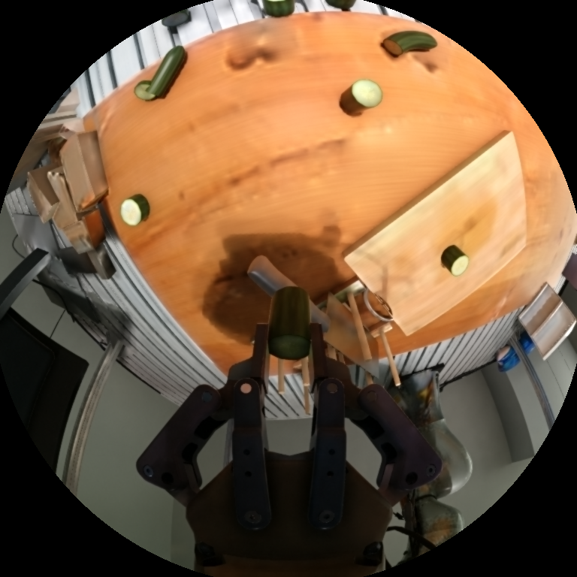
The estimated depth of the wooden cutting board at <429, 222> from the camera is 19.8cm.
The estimated depth of the wooden dish rack at <345, 291> from the camera is 27.2cm.
The estimated depth of point <216, 309> from the camera is 31.2cm.
The estimated depth of point <427, 317> from the camera is 30.9cm.
The estimated depth of the brown box at <88, 170> from the camera is 13.0cm.
